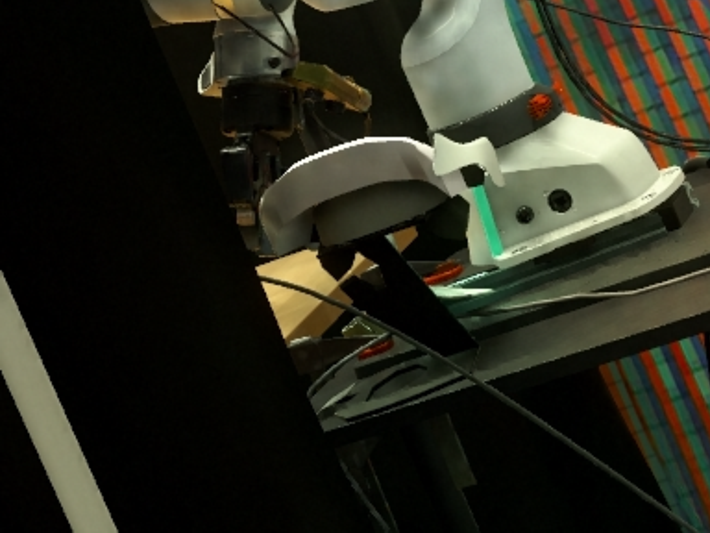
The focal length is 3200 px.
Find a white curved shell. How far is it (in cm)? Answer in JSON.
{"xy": [339, 202], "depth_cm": 291.3}
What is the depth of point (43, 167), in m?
2.440
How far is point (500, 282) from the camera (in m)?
3.045
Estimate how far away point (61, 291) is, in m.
2.462
